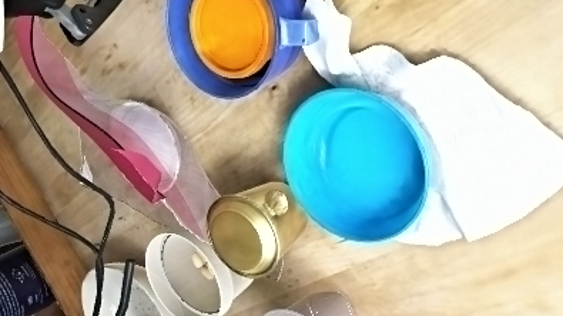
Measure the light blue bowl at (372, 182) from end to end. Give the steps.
Actual size ~ 11.0 cm
Opposite edges: (341, 237), (370, 92)
Size in the image = sqrt((370 - 341)**2 + (237 - 92)**2) = 148 px
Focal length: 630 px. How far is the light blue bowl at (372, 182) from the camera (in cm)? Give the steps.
Depth = focal length * actual size / size in the image = 630 * 11.0 / 148 = 46.8 cm
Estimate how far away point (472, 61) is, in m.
0.414
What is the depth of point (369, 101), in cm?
45.9
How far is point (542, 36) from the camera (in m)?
0.383
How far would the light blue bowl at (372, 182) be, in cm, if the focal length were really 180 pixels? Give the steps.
Depth = focal length * actual size / size in the image = 180 * 11.0 / 148 = 13.4 cm
